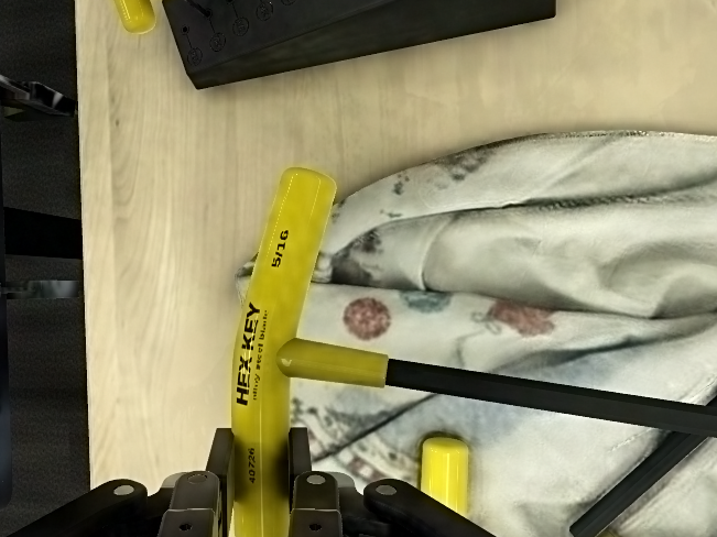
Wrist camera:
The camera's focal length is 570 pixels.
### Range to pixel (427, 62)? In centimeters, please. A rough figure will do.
32 centimeters.

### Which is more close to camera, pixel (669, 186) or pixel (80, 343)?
Pixel (669, 186).

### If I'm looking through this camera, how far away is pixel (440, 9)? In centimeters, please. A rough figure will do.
30 centimeters.

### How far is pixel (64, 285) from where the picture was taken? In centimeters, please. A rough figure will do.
55 centimeters.

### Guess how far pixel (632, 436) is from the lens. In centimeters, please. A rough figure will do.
29 centimeters.

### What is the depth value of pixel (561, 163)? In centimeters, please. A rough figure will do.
31 centimeters.

